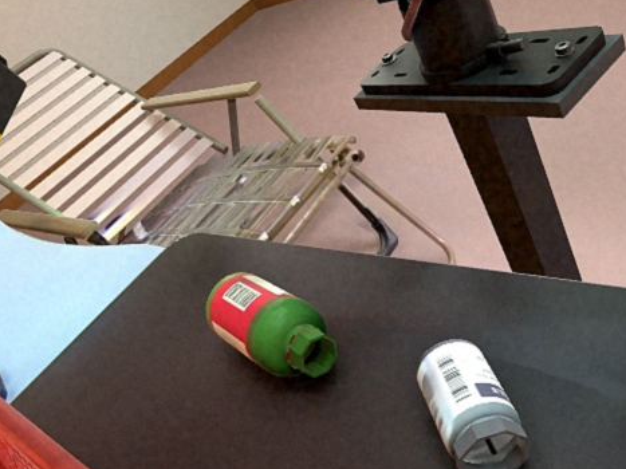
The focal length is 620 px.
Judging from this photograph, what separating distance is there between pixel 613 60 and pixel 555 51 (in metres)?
0.039

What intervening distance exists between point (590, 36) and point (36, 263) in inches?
24.83

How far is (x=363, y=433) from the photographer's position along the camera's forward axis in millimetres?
275

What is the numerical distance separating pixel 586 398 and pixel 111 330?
34.4 centimetres

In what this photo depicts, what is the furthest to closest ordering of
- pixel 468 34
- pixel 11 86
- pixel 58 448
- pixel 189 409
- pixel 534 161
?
pixel 534 161, pixel 468 34, pixel 189 409, pixel 58 448, pixel 11 86

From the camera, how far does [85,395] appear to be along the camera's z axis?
1.356 ft

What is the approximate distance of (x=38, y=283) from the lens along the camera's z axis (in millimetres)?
688

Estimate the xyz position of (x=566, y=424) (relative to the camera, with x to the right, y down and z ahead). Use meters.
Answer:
(0.097, 0.073, 0.230)

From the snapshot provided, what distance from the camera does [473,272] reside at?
0.319m

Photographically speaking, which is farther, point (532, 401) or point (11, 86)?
point (532, 401)

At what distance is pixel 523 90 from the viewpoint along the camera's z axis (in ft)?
1.336

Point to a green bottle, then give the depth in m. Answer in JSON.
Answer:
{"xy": [263, 311], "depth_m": 0.311}

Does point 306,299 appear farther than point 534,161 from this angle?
No

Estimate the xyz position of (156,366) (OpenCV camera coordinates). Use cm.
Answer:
(-10.0, 8.5, 39.9)

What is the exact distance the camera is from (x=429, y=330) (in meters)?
0.303

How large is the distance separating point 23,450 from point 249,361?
13.1 centimetres

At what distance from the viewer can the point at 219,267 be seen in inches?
18.03

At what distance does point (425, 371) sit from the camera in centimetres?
24.9
